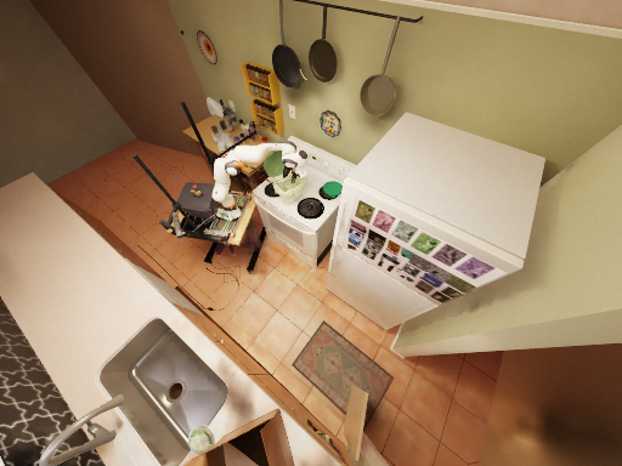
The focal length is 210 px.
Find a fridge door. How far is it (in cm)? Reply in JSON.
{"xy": [367, 293], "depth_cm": 170.9}
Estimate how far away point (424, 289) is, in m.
1.18
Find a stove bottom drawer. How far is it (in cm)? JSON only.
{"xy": [312, 265], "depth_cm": 239.6}
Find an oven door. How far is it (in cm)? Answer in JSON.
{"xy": [309, 243], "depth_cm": 201.4}
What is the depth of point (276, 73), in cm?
168.7
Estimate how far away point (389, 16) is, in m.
1.04
